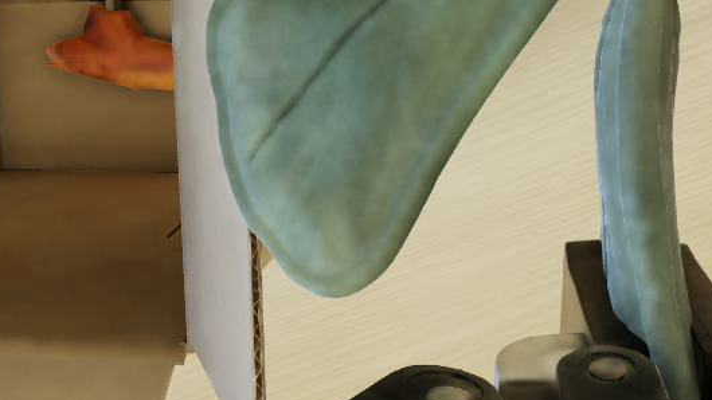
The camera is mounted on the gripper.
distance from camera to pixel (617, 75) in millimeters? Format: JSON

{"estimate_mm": 142}

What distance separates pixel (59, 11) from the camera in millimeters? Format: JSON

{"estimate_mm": 651}

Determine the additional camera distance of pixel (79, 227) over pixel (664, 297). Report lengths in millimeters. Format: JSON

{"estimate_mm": 428}

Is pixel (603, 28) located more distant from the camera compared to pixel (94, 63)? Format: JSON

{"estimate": false}

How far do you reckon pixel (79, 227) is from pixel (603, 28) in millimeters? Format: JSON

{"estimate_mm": 443}

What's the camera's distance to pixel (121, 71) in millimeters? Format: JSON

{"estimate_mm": 633}

